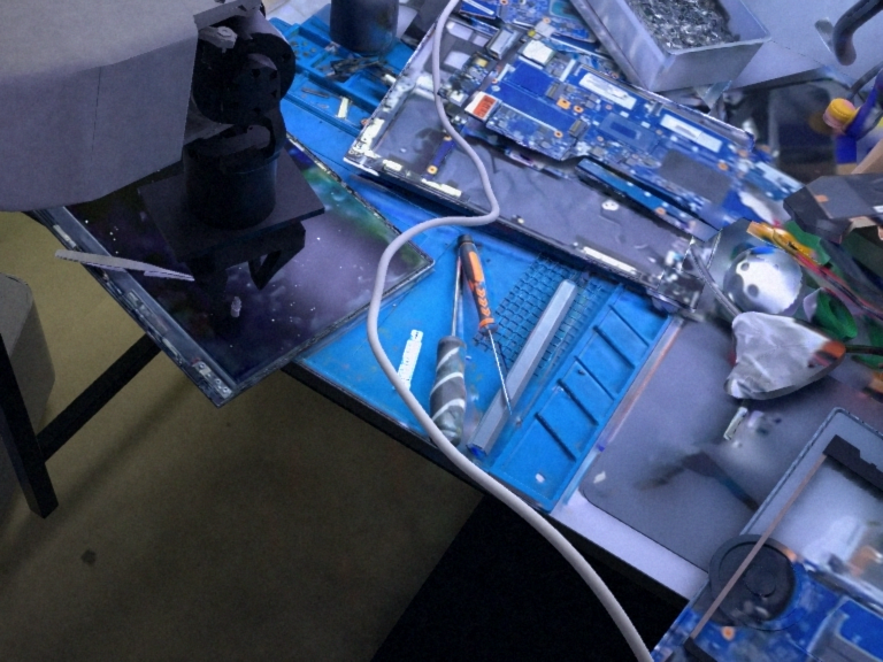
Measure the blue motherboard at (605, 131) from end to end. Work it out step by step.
True size ≈ 27.7 cm
Edge pixels: (497, 74), (780, 224)
Size in pixels = √((780 - 497)² + (224 - 74)²) = 320 px
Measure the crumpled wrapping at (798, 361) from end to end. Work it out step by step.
True size ≈ 7.8 cm
Edge pixels: (733, 352), (836, 367)
Size in pixels = √((836 - 733)² + (367 - 352)²) = 104 px
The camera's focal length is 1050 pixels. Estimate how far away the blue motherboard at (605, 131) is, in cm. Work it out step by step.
Distance = focal length · true size / size in pixels = 1050 · 27.7 / 320 = 90.9 cm
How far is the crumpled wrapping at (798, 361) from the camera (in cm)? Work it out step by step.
Distance = focal length · true size / size in pixels = 1050 · 7.8 / 104 = 78.8 cm
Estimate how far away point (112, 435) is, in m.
1.587
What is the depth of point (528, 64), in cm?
94.8
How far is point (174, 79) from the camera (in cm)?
52.9
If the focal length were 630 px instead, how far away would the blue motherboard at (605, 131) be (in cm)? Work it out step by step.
Distance = focal length · true size / size in pixels = 630 · 27.7 / 320 = 54.5 cm
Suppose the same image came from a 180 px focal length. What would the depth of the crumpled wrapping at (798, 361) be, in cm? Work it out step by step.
Distance = focal length · true size / size in pixels = 180 · 7.8 / 104 = 13.5 cm
